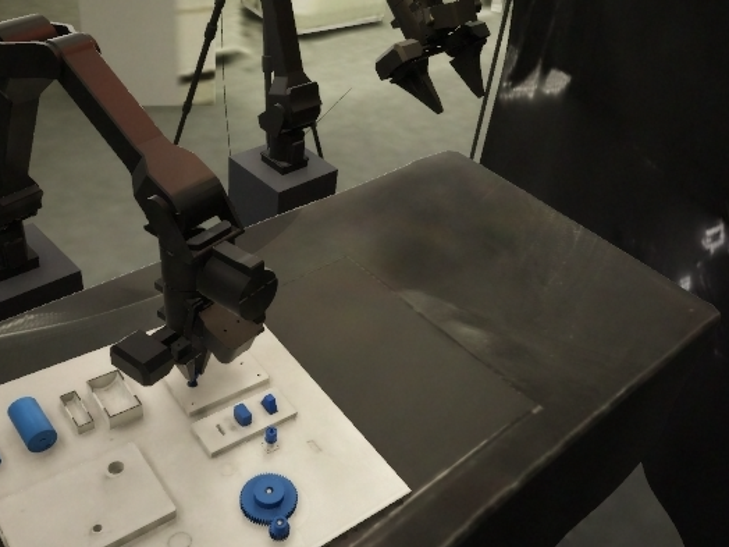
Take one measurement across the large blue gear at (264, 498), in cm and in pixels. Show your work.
Actual size ≈ 6.2 cm
Endpoints: (239, 498), (297, 498)
Size in the image = 297 - 239 = 58 px
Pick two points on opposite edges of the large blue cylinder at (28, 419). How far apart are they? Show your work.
Actual size ≈ 6.6 cm
Endpoints: (16, 399), (47, 449)
Size in the image = √((47 - 16)² + (449 - 399)²) = 59 px
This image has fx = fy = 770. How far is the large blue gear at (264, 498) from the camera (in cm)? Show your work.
Distance from the camera = focal length · actual size / size in the image = 770 · 6.2 / 58 = 82.3 cm
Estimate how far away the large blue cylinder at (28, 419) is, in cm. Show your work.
Distance from the camera = focal length · actual size / size in the image = 770 · 6.6 / 59 = 86.1 cm
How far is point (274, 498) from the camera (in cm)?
82.3
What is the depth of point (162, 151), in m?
0.765
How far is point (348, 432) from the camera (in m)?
0.934
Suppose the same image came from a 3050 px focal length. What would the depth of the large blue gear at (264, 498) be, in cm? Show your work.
Distance from the camera = focal length · actual size / size in the image = 3050 · 6.2 / 58 = 326.0 cm
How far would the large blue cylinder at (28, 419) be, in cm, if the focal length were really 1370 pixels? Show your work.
Distance from the camera = focal length · actual size / size in the image = 1370 · 6.6 / 59 = 153.3 cm
